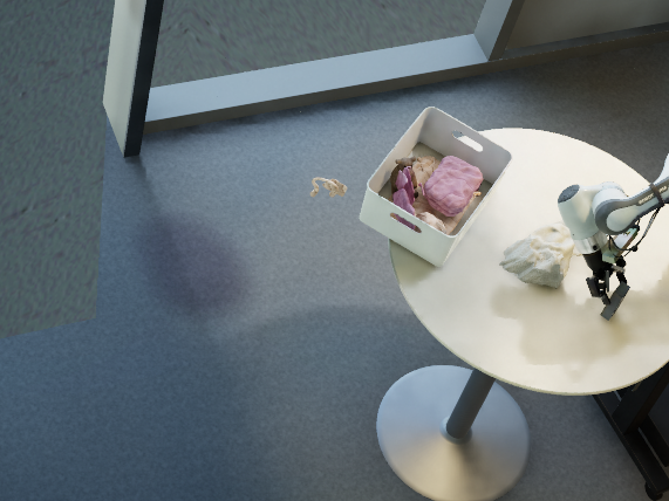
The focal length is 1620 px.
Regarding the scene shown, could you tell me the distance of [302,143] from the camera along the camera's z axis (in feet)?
20.08

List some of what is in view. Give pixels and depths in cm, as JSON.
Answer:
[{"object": "dark rectangular slab", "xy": [606, 314], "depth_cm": 452.6}, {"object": "pink cloth", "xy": [454, 180], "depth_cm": 462.0}, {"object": "beige cloth", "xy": [540, 258], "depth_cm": 456.8}, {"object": "white plastic bin", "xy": [435, 132], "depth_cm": 472.6}]

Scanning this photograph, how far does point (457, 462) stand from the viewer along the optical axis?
17.824ft

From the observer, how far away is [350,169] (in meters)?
6.09

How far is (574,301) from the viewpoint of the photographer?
4561 millimetres

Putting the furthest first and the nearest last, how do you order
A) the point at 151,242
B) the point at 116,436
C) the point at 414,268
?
the point at 151,242 → the point at 116,436 → the point at 414,268

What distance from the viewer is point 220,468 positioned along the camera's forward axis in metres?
5.28

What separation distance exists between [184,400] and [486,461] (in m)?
1.03

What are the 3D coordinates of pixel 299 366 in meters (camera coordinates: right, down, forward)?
(-0.120, 0.399, 5.554)

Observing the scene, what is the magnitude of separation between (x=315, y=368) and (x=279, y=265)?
0.43 metres

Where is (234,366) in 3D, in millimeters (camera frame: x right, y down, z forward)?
(-338, 396, 5505)

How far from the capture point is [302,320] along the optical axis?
5.67 metres

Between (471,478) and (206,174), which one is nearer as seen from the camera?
(471,478)

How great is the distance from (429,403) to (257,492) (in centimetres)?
69.7

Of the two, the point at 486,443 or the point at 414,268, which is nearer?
the point at 414,268

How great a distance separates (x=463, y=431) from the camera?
5423 mm

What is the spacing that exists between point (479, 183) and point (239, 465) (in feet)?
4.34

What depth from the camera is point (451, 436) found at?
5461 millimetres
